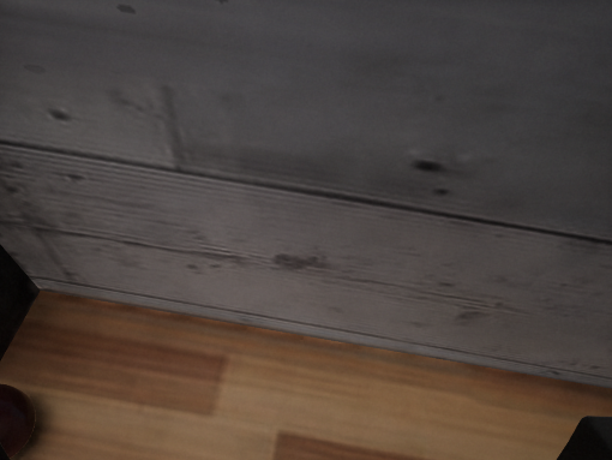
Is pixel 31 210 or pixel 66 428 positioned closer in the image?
pixel 31 210

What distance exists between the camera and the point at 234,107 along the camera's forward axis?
0.126 m

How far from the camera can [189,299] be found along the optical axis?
236 millimetres

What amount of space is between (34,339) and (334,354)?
0.472 feet

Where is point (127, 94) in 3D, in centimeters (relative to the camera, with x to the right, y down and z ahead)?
(-4.5, -3.4, 12.8)

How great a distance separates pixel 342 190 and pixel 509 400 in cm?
15.7

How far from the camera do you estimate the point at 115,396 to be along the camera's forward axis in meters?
0.231

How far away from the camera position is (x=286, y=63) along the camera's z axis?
11.2 centimetres

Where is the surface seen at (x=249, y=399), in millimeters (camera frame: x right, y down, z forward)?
(-26, 78, 234)

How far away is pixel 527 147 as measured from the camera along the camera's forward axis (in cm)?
12.2

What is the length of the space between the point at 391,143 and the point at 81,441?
0.618ft

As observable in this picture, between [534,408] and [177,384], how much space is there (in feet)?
0.551

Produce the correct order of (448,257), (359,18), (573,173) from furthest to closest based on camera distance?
(448,257) > (573,173) > (359,18)

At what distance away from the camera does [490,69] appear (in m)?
0.105

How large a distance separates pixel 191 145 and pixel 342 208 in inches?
1.90

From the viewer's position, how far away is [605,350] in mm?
211

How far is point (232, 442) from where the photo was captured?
0.734 feet

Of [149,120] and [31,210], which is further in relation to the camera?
[31,210]

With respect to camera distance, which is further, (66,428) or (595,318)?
(66,428)

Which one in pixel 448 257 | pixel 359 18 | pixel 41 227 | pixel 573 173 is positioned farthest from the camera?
pixel 41 227

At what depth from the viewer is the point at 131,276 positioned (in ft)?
0.734

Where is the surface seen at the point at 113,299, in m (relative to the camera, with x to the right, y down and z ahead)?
(-0.095, 0.034, 0.251)

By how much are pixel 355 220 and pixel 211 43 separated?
0.071 meters
